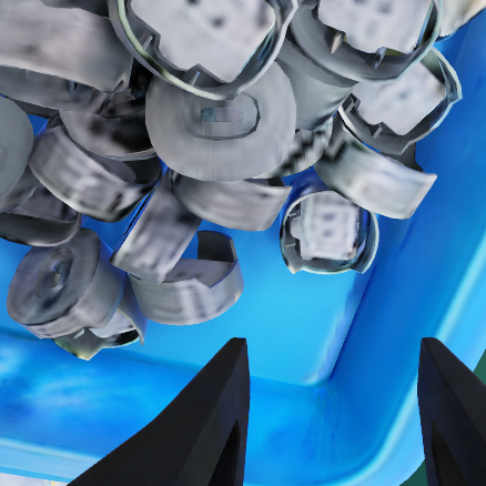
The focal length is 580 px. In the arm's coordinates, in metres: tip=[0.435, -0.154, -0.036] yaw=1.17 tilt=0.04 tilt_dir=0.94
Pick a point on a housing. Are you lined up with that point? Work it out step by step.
Housing: pixel (186, 29)
Spot straight below the gripper: (323, 238)
Offset right in the picture ≈ -0.023 m
Offset up in the picture ≈ 0.063 m
Picture right, in the arm's axes = (cos(yaw), sin(yaw)) = (cos(1.17), sin(1.17)) = (0.390, 0.921)
Picture up, in the arm's axes = (-sin(yaw), cos(yaw)) = (-0.921, 0.390)
Move = offset right × picture right + offset up × picture up = -0.023 × (0.390, 0.921) + 0.063 × (-0.921, 0.390) = (-0.067, 0.003) m
Target = tip + move = (0.435, -0.154) + (-0.067, 0.003) = (0.368, -0.151) m
Distance to move = √((-0.067)² + 0.003²) = 0.067 m
Lined up (within 0.02 m)? 0.067 ≥ 0.02, so no
